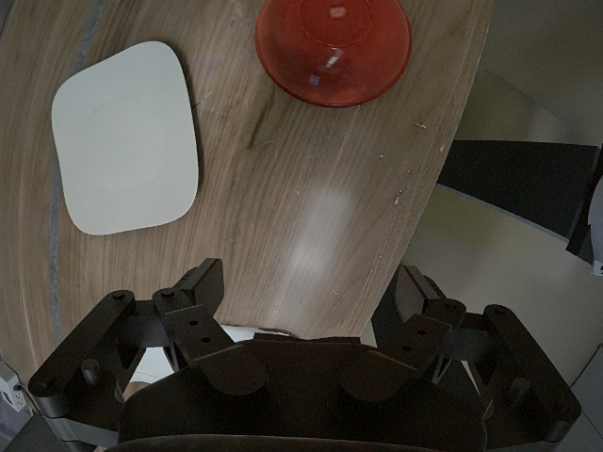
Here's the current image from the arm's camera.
(1) Which lies at a shorter distance from the camera: the white power strip box seen at <8, 379> or point <283, 228>?
Solution: Point <283, 228>
(2) Estimate, in the real 3D scene, the distance from point <114, 148> to the white power strip box seen at <8, 379>.
Solution: 709 millimeters
(3) Tell me the distance from the camera to the white dish seen at <140, 124>.
Solution: 314 millimeters
(4) How far from the camera would you say point <221, 393> is?
Solution: 52 millimeters
